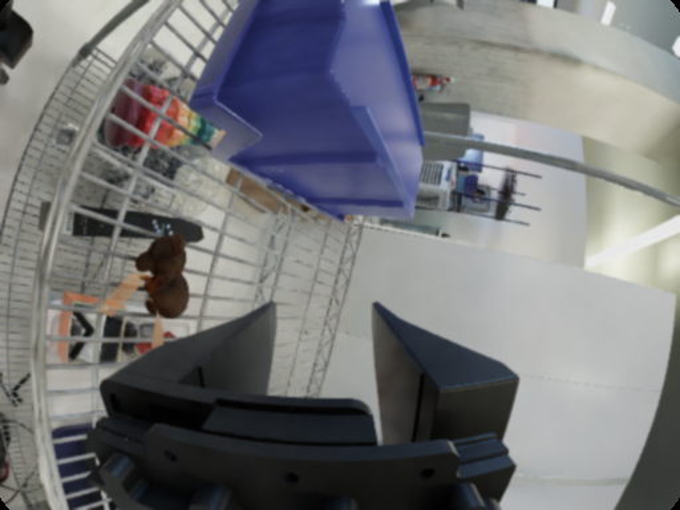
Tell me how far into the scene the brown plush at (162, 283) sits, measured from the camera. [centimetres] Round it. Leave out the unit. 15
I wonder if point (266, 474) is further away from the camera than the blue storage box at (345, 89). Reply YES or NO. NO
Which has the larger distance to the camera, point (210, 126) or point (100, 109)? point (210, 126)
